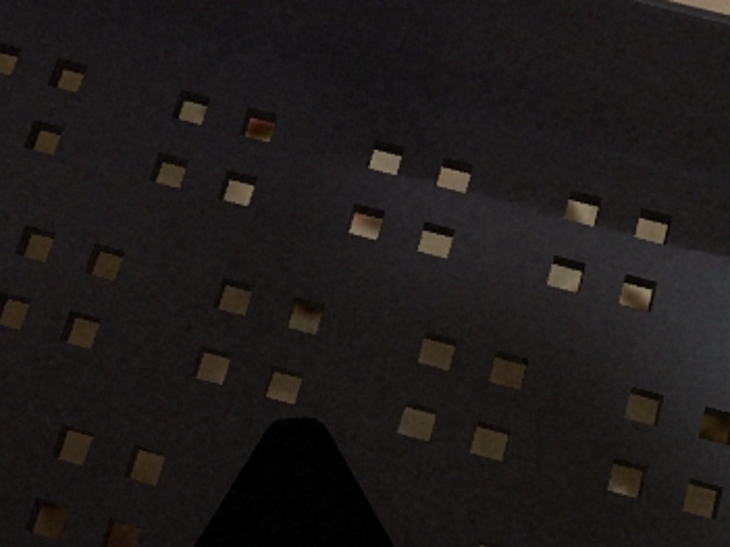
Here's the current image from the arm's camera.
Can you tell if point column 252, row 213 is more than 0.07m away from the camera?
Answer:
yes
